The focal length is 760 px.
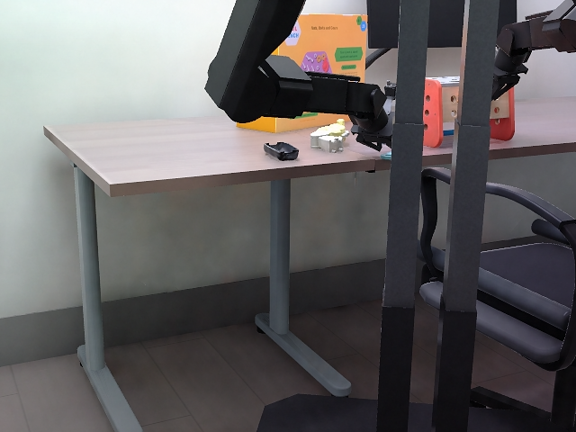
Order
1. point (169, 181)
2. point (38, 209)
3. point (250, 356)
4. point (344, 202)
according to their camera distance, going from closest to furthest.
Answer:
point (169, 181), point (38, 209), point (250, 356), point (344, 202)

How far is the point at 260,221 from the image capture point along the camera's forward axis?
2.512 metres

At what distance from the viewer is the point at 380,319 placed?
2622mm

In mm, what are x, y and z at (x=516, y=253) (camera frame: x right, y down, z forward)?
(556, 91, 1845)

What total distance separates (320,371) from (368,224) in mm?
733

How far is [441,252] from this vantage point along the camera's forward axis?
167.6 centimetres

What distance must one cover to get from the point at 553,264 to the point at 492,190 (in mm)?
444

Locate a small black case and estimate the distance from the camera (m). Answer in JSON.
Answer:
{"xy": [289, 153], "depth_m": 1.639}

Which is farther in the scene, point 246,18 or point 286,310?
point 286,310

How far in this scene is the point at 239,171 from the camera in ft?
5.054

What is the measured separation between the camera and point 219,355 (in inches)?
91.80

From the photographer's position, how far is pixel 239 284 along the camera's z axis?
253.0 cm

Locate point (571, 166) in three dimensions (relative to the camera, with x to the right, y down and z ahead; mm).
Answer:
(1154, -203, 3076)

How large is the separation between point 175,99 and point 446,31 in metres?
0.907

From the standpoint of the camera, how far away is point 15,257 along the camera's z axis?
2.190 metres

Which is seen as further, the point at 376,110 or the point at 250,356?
the point at 250,356

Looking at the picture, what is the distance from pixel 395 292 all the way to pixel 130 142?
0.927 metres

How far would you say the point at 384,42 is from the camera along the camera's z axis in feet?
7.702
